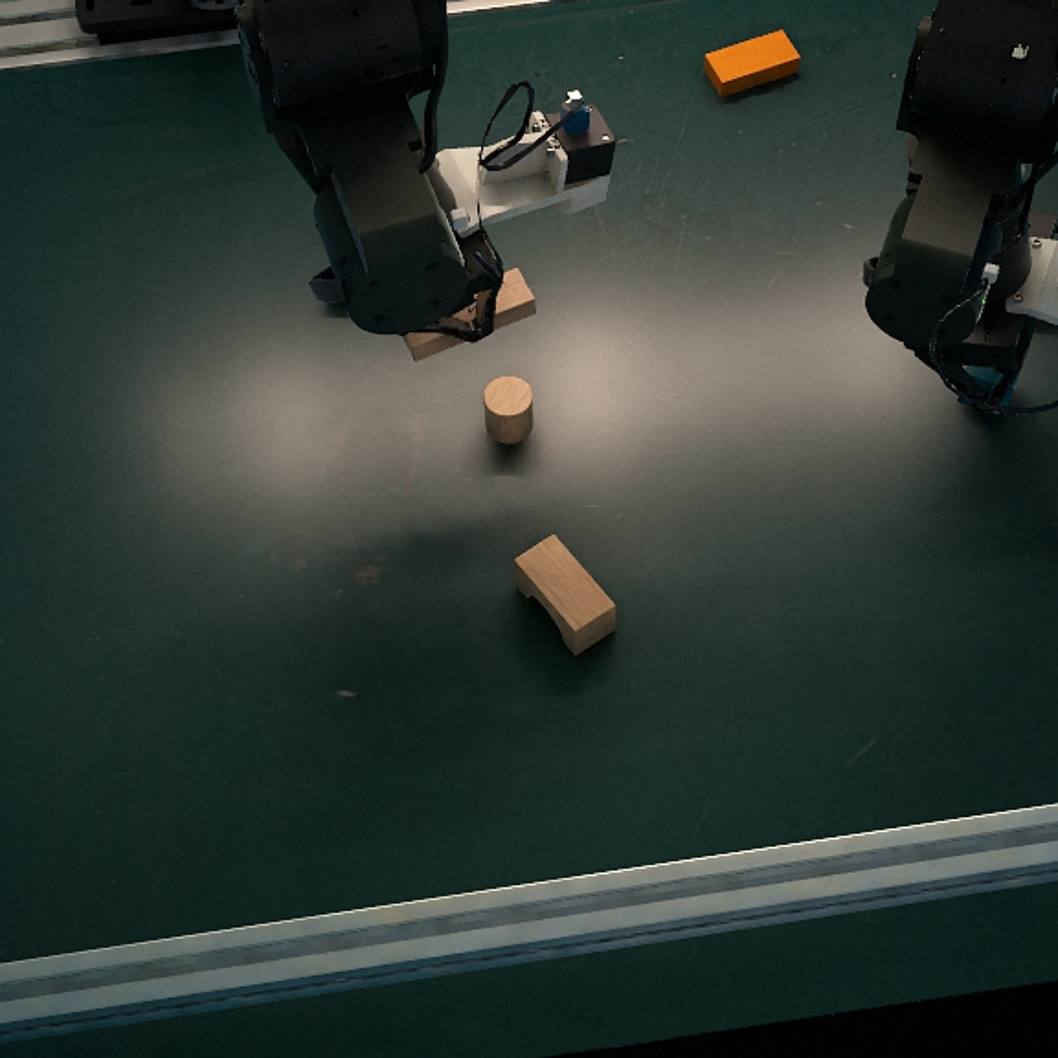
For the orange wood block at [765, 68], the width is three centimetres.
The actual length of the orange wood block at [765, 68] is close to six centimetres.
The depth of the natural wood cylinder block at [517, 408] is one hundred fourteen centimetres.
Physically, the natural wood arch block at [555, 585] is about six centimetres in length.
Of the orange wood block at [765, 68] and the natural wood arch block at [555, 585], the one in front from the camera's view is the natural wood arch block.
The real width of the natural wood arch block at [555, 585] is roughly three centimetres.
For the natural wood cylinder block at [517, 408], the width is three centimetres.
